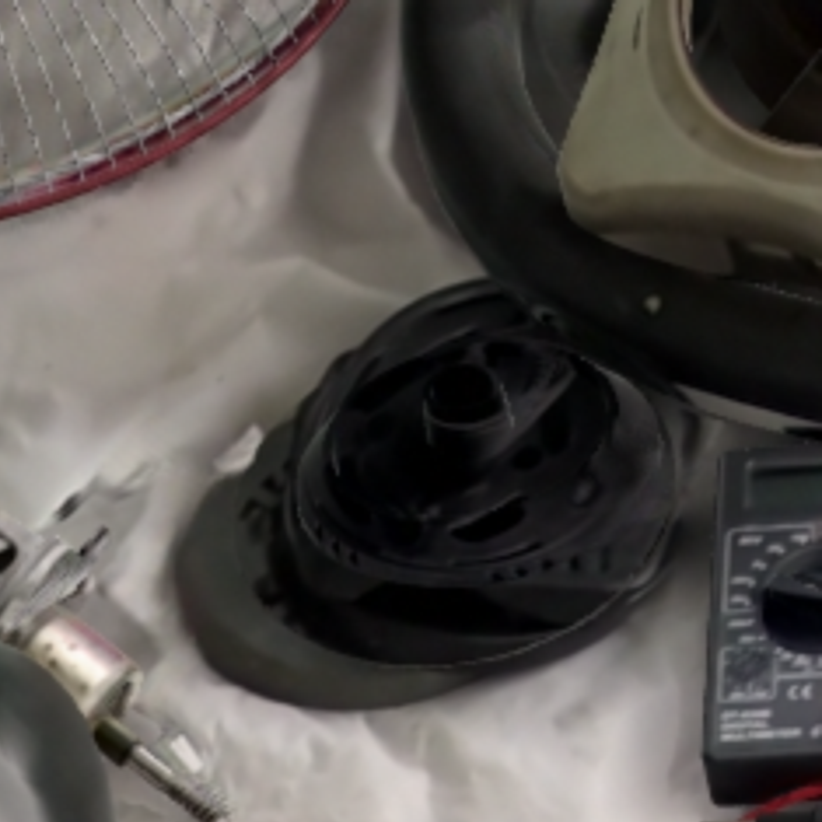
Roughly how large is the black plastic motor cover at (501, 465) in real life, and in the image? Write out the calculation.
Real size ≈ 11.3 cm
Opposite edges: (301, 465), (660, 465)
Size in the image = 660 - 301 = 359 px
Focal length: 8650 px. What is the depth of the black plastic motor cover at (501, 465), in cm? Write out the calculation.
Distance = focal length * real size / size in the image = 8650 * 11.3 / 359 = 272.3 cm
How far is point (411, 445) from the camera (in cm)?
271.3
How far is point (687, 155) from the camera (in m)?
2.71
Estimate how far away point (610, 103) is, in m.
2.74
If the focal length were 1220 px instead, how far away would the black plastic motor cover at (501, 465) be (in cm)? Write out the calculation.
Distance = focal length * real size / size in the image = 1220 * 11.3 / 359 = 38.4 cm
